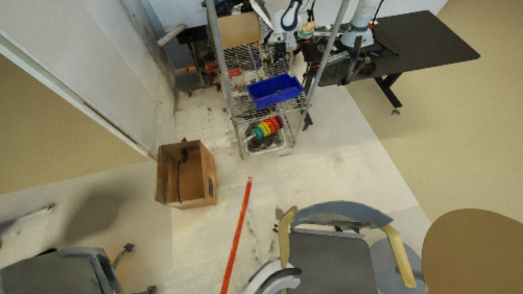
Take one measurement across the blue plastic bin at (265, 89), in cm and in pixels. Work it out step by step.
Real size ≈ 16.9 cm
Edge pixels: (271, 77), (279, 102)
Apparent size = √((279 − 271)² + (102 − 77)²) = 26 px
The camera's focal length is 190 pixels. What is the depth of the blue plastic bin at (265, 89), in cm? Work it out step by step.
Distance from the camera = focal length × real size / apparent size = 190 × 16.9 / 26 = 123.5 cm
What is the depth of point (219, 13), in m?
1.523
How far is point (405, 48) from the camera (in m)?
1.445
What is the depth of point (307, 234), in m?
1.108
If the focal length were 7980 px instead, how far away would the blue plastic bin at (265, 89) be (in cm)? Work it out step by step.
Distance from the camera = focal length × real size / apparent size = 7980 × 16.9 / 26 = 5187.0 cm
